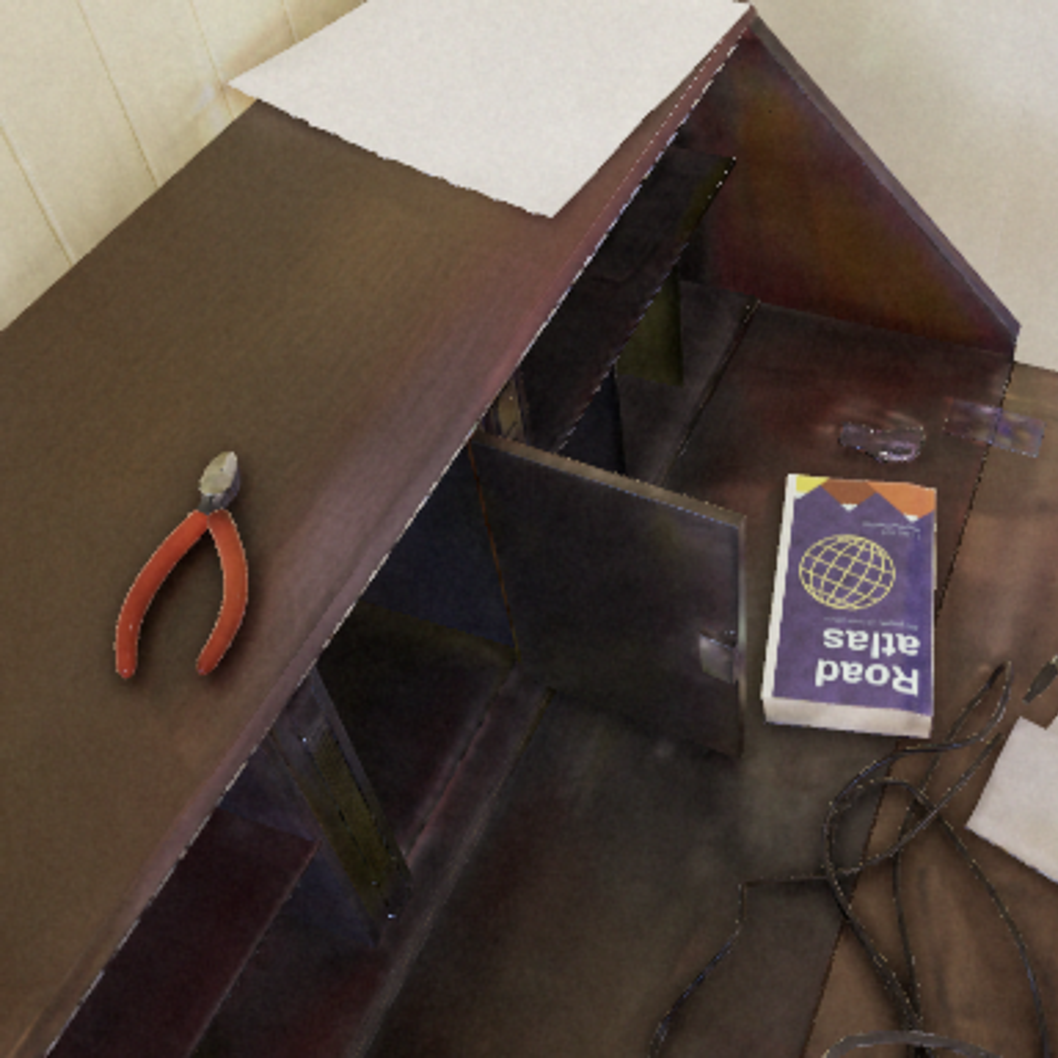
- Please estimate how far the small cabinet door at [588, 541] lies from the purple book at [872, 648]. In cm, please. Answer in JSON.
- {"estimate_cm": 22.3}
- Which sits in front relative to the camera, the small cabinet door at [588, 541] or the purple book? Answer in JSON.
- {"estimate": "small cabinet door"}
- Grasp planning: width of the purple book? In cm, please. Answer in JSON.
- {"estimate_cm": 10.4}
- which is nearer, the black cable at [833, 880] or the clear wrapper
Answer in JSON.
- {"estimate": "black cable"}
